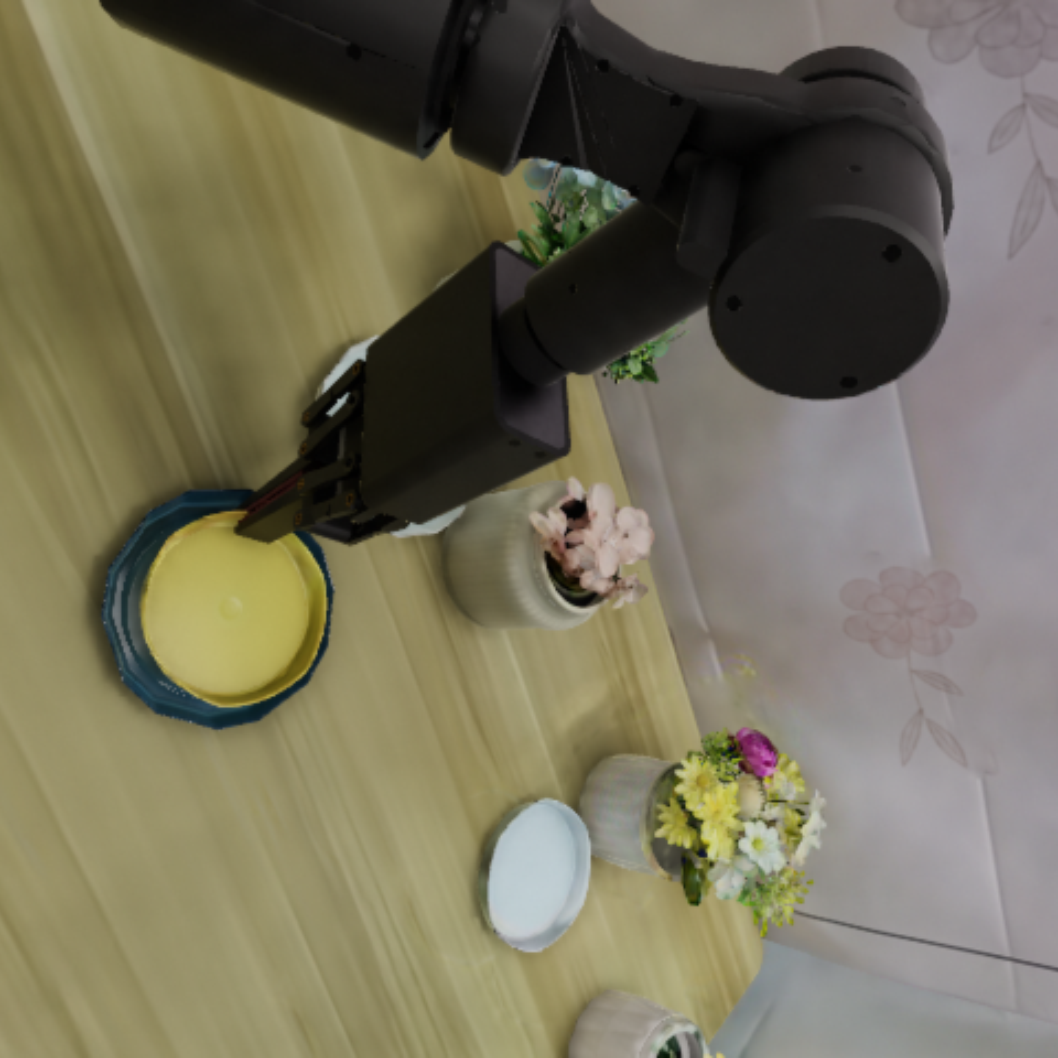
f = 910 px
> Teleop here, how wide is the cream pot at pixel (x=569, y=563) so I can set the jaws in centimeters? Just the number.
10.2
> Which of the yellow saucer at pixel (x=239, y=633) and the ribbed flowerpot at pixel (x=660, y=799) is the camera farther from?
ribbed flowerpot
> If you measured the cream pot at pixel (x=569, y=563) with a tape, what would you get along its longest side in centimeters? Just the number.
15.3
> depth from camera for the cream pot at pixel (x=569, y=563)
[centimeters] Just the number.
58.5
